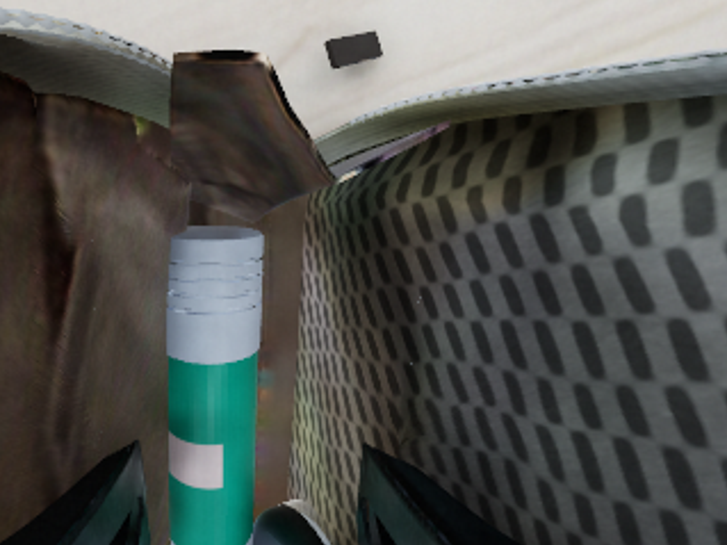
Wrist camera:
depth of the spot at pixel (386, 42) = 11.5 cm
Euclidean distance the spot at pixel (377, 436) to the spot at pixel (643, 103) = 6.6 cm
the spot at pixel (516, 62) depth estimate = 12.7 cm
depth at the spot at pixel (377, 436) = 9.0 cm
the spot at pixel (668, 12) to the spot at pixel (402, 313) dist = 10.7 cm
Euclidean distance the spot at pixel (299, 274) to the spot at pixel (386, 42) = 6.3 cm
